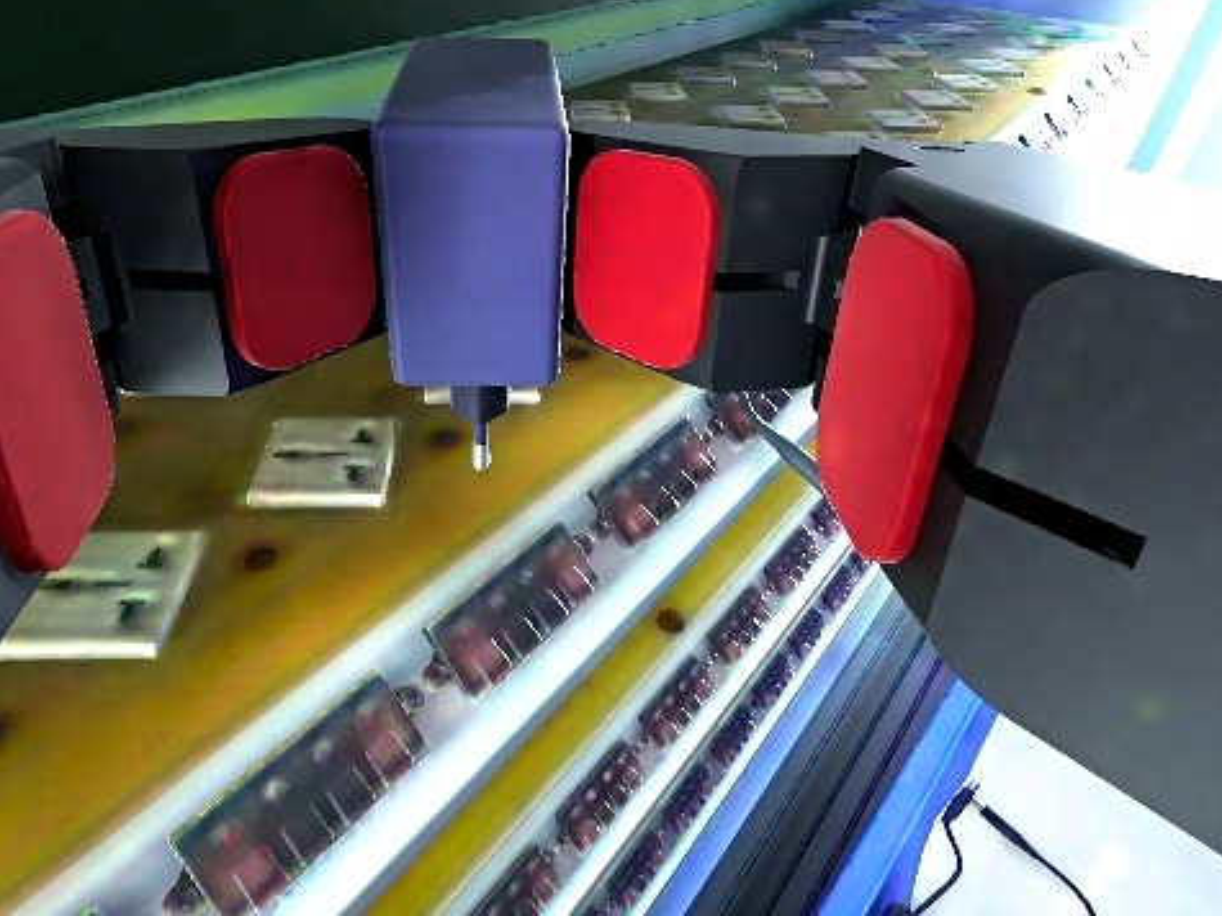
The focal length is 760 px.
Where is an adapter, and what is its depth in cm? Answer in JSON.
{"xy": [495, 114], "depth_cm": 12.7}
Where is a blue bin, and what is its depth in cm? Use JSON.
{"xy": [873, 865], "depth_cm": 39.3}
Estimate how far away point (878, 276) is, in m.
0.081
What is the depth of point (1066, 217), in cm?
6.6
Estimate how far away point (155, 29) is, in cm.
38.8
